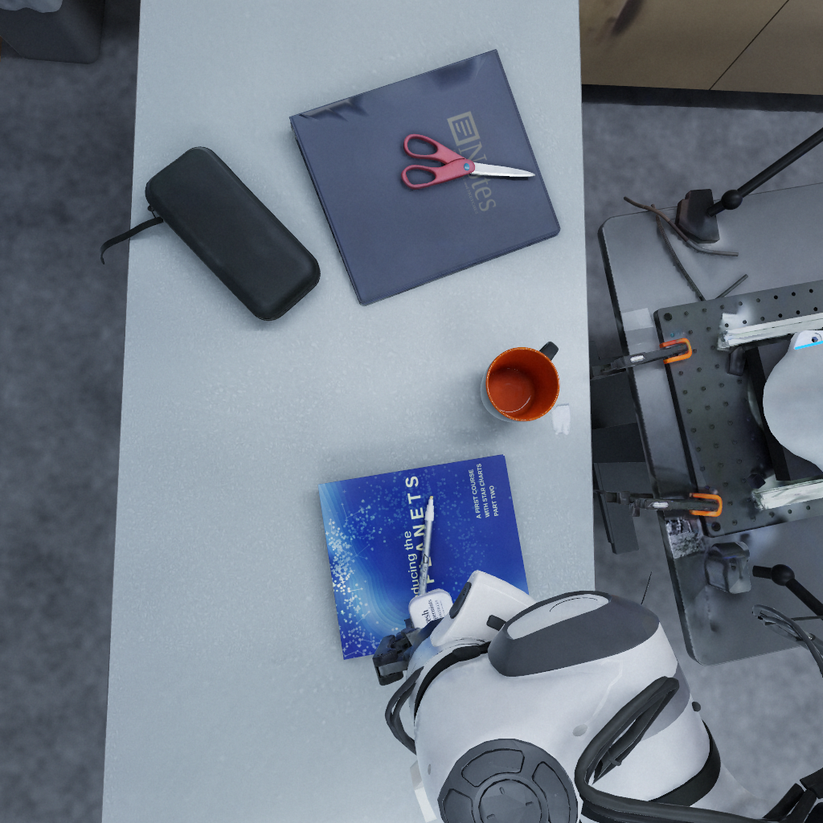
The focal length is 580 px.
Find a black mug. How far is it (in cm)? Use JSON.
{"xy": [519, 378], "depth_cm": 76.4}
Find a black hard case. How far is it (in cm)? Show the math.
Position in the image: (204, 184)
Endpoints: (167, 166), (297, 302)
Apparent size = √((297 − 167)² + (302 − 166)²) = 188 px
Physical size ≈ 22.9 cm
Depth = focal length × physical size / apparent size = 580 × 22.9 / 188 = 70.6 cm
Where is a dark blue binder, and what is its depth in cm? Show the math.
Position in the image: (472, 94)
Endpoints: (324, 212), (528, 139)
Apparent size = √((528 − 324)² + (212 − 139)²) = 217 px
Physical size ≈ 29.2 cm
Depth = focal length × physical size / apparent size = 580 × 29.2 / 217 = 78.0 cm
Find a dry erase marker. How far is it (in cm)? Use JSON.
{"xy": [428, 535], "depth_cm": 70.4}
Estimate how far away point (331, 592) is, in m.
0.735
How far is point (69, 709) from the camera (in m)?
1.406
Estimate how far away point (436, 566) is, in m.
0.711
